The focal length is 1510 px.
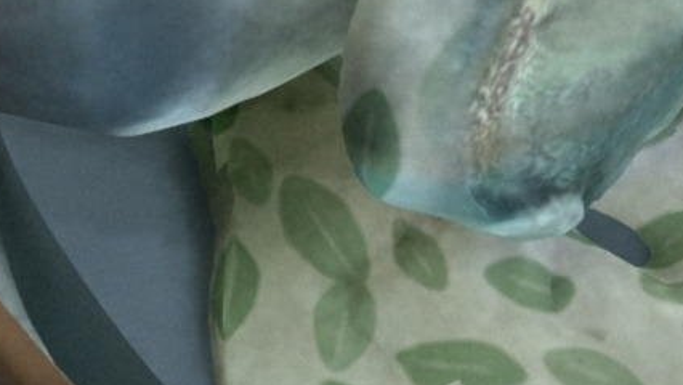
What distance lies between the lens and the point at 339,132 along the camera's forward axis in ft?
0.876

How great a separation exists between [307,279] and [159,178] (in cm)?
3.8

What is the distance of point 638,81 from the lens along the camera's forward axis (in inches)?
8.85

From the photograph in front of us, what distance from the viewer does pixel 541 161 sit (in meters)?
0.221

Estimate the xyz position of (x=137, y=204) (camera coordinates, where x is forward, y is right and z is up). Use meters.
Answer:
(0.271, -0.037, -0.002)

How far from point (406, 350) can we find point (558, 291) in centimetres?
2.8

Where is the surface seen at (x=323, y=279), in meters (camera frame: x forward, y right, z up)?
(0.256, -0.003, -0.015)

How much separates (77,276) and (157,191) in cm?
2.4

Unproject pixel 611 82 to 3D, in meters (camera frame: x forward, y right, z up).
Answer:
(0.221, 0.039, 0.016)

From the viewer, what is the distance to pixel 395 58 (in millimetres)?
206

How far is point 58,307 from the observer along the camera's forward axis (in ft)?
0.884

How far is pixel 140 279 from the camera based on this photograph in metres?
0.258

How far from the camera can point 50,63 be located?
0.213 metres

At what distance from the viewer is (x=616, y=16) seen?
21.8 cm

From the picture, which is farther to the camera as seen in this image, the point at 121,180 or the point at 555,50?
the point at 121,180

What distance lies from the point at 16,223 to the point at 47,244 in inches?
0.58

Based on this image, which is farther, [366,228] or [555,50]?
[366,228]

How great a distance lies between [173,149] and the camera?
0.925 feet

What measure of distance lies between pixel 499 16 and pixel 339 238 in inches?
2.64

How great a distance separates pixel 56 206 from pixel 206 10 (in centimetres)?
6.5
